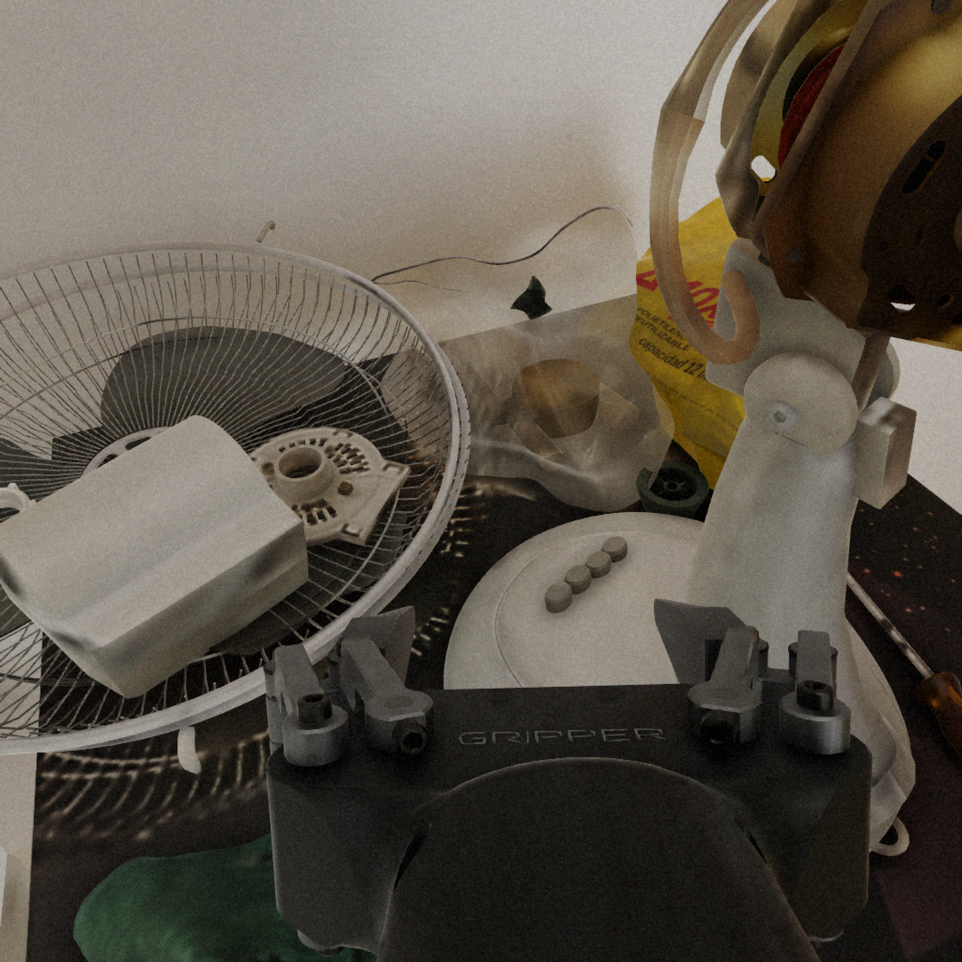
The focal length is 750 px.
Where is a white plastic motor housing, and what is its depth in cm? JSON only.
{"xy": [106, 553], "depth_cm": 34.9}
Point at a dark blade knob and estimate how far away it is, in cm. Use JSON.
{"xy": [690, 490], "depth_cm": 52.5}
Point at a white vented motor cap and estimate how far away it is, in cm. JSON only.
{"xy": [359, 517], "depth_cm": 46.7}
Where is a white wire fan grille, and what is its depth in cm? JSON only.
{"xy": [414, 325], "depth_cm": 53.6}
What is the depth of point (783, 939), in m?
0.067
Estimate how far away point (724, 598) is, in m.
0.315
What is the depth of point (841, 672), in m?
0.318
